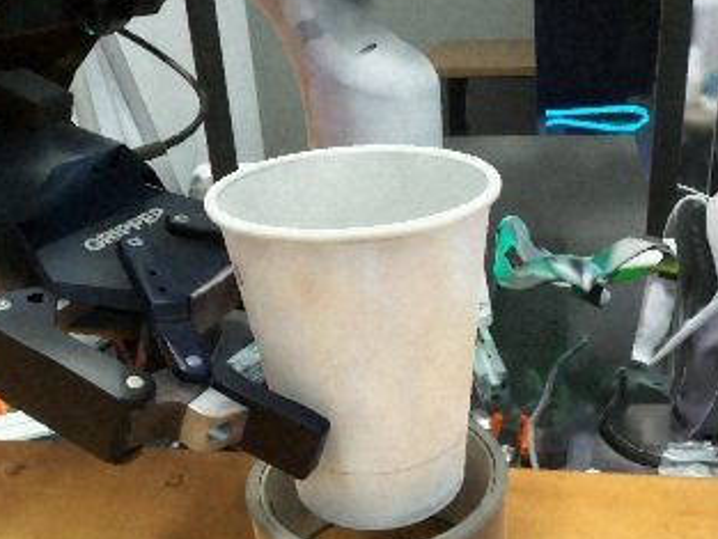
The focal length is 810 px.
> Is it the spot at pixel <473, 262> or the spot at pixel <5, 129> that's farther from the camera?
the spot at pixel <5, 129>
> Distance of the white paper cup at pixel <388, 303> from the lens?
219 mm
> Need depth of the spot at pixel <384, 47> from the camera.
626 mm
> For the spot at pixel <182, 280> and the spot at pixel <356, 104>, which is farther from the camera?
the spot at pixel <356, 104>
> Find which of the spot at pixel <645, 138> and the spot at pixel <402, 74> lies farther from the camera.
the spot at pixel <645, 138>
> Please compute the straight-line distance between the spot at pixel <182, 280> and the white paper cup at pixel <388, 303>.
89 mm
